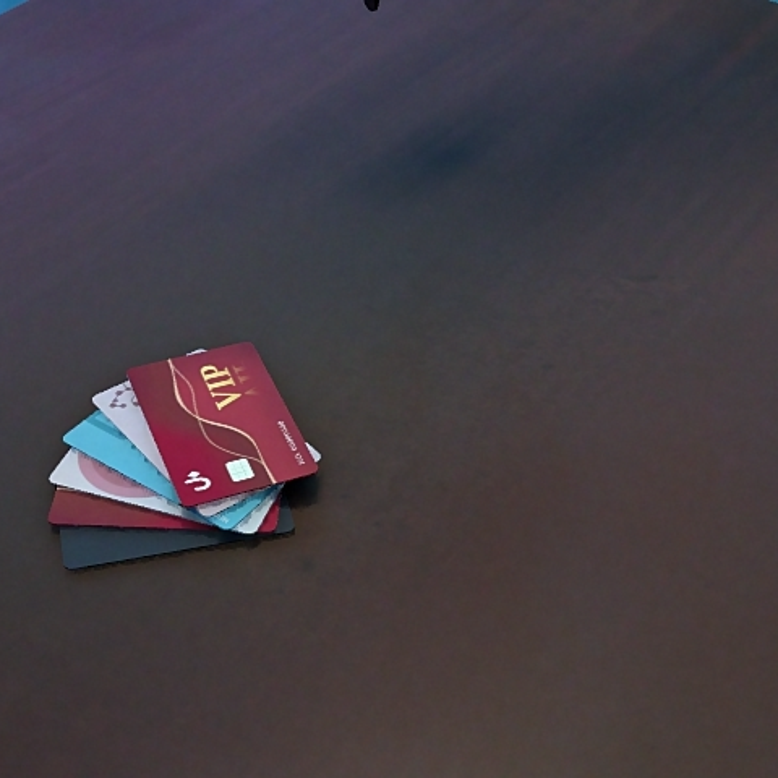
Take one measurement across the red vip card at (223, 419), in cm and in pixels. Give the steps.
Physical size ≈ 5.5 cm
Edge pixels: (157, 448), (280, 396)
Apparent size = √((280 - 157)² + (448 - 396)²) = 134 px
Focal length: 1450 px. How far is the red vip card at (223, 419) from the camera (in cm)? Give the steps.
Distance from the camera = focal length × physical size / apparent size = 1450 × 5.5 / 134 = 59.5 cm
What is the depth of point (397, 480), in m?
0.58
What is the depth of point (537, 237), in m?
0.71
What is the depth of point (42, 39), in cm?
83.9
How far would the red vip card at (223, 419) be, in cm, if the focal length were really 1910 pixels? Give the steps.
Distance from the camera = focal length × physical size / apparent size = 1910 × 5.5 / 134 = 78.4 cm
